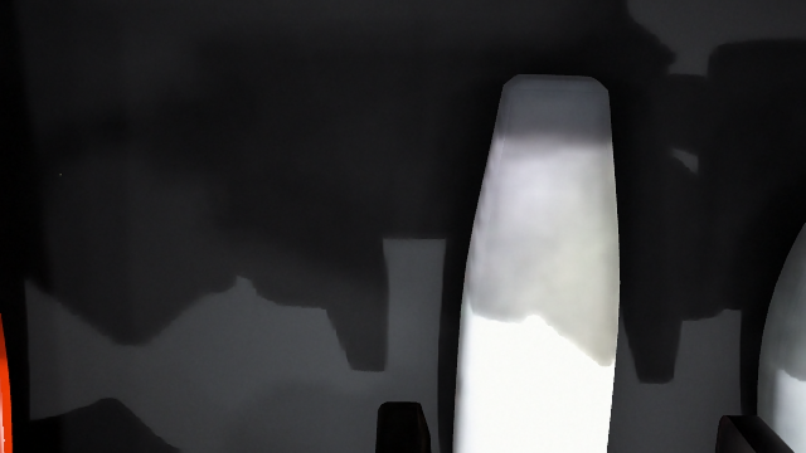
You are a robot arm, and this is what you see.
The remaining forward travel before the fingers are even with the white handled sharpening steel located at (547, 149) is 0.9 centimeters.
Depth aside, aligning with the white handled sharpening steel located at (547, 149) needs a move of 0.4 centimeters left and 5.2 centimeters up.
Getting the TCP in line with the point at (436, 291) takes 2.1 centimeters left and 2.1 centimeters up.
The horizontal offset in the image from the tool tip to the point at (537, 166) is 0.5 centimeters left.
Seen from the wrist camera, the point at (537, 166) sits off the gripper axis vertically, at 4.9 centimeters up.
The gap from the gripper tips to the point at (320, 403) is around 5.3 centimeters.
